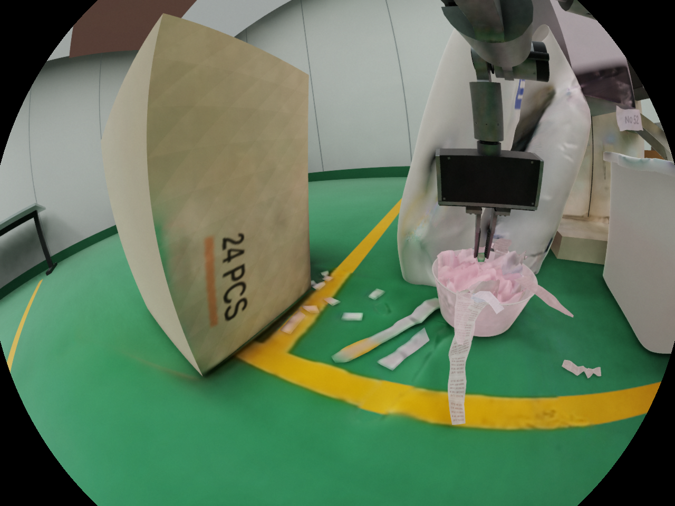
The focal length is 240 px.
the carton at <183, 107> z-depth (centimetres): 17.0
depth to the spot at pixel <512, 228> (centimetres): 46.0
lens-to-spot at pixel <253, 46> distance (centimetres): 21.9
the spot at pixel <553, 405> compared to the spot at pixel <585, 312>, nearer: spot at pixel <553, 405>
